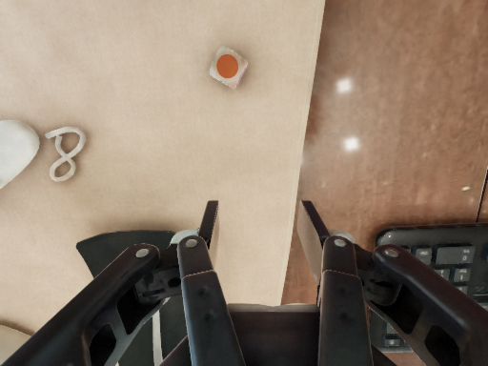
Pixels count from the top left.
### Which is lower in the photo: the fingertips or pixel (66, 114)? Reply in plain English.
The fingertips are lower in the photo.

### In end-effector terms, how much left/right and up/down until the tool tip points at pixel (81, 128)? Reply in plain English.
145 mm left and 37 mm up, roughly.

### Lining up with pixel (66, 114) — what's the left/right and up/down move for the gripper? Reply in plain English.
Slide 155 mm left and 47 mm up.

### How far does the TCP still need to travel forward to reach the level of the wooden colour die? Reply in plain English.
Roughly 53 mm ahead of the tips.

